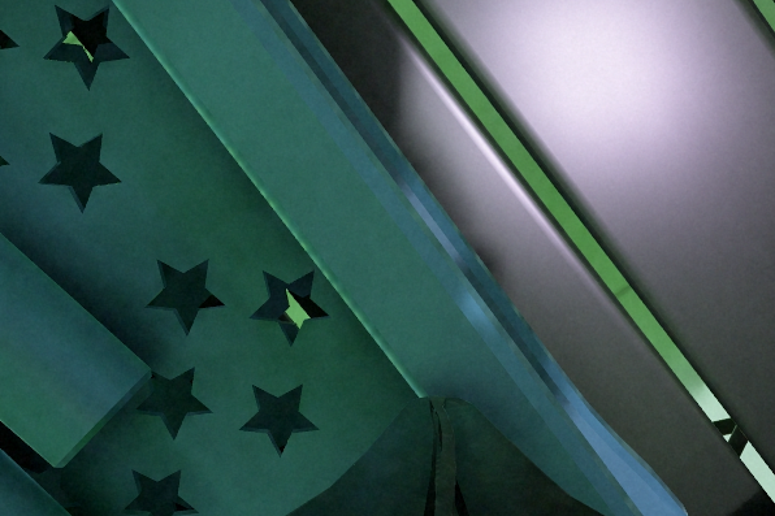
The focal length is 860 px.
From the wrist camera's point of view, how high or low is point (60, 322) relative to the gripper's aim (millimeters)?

3 millimetres up

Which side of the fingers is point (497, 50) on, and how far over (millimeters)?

15 millimetres to the right

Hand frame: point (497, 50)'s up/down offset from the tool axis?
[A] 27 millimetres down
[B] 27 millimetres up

B

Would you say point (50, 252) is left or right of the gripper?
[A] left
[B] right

A

